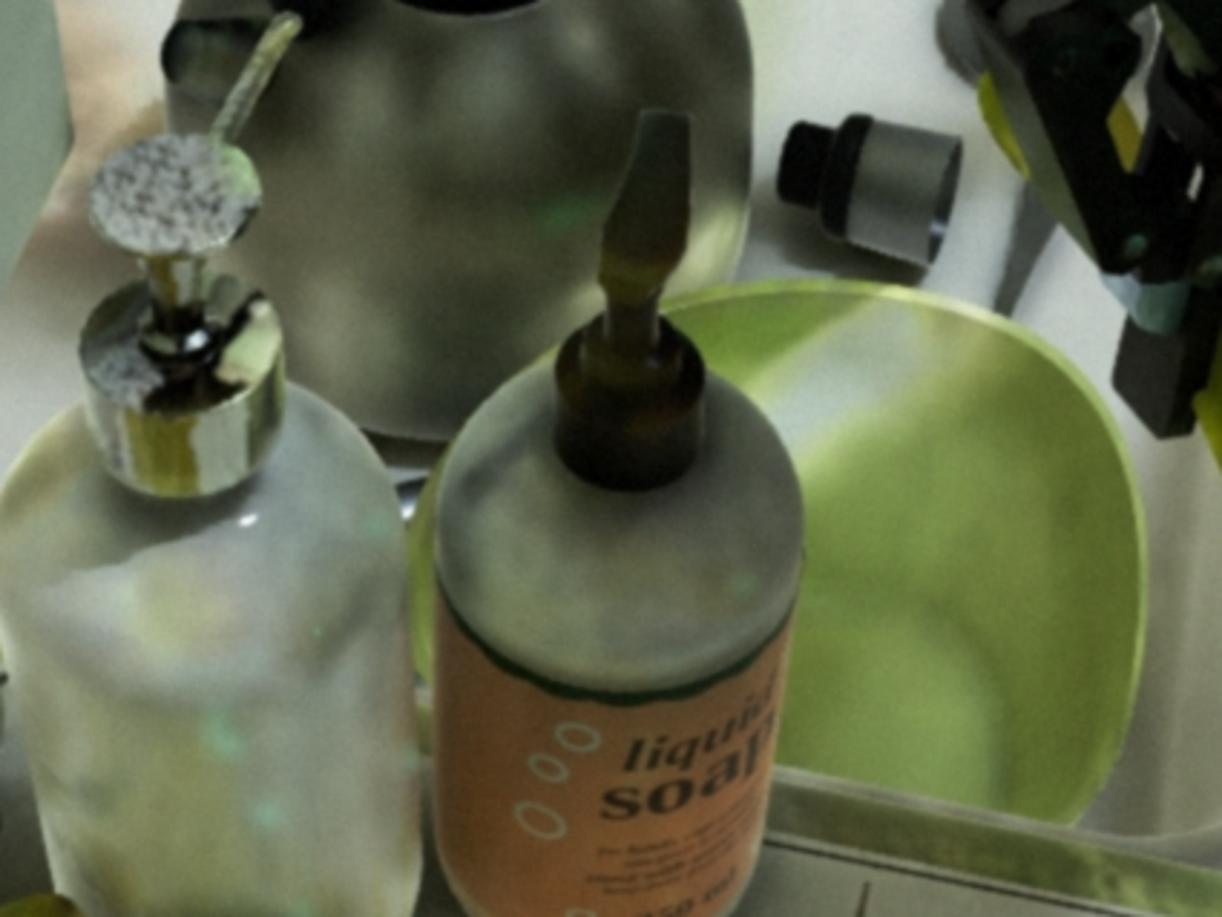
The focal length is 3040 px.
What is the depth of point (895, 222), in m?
0.946
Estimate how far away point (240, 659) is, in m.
0.502
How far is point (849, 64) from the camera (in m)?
1.033
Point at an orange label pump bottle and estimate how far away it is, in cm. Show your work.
Pixel: (682, 622)
Edge pixels: (431, 659), (784, 678)
Apparent size = √((784 − 431)² + (678 − 659)²) = 354 px
Actual size ≈ 6.5 cm
Depth = focal length × actual size / apparent size = 3040 × 6.5 / 354 = 55.8 cm
